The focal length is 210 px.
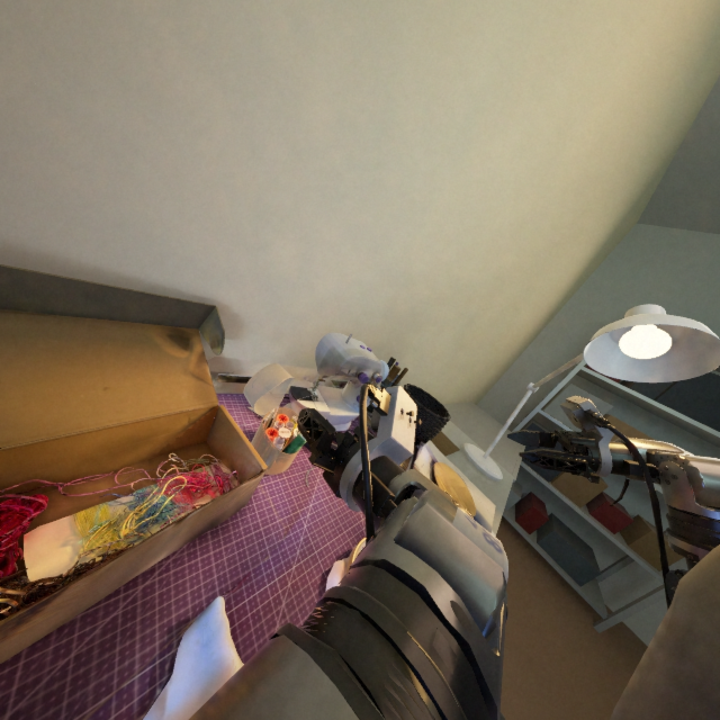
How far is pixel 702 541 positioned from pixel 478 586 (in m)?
0.40

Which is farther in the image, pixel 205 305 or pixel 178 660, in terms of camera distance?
pixel 205 305

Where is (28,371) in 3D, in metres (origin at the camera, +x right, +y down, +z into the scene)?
(-0.271, 0.010, 0.173)

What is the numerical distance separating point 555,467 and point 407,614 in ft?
1.25

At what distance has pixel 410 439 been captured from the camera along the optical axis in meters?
0.21

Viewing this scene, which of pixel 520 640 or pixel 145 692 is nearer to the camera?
pixel 145 692

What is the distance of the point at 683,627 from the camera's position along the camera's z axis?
120mm

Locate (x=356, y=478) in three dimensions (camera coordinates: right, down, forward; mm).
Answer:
(-3, 101, 180)

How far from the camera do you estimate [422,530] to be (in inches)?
3.84

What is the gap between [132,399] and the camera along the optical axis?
21.5cm

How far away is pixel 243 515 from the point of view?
0.25 metres

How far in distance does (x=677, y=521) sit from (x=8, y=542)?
65.4cm

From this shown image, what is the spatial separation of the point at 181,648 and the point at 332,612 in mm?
193

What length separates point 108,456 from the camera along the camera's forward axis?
208mm

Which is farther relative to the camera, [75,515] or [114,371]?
[114,371]

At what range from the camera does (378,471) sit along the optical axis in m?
0.18

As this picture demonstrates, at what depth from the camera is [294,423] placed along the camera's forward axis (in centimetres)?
33.6
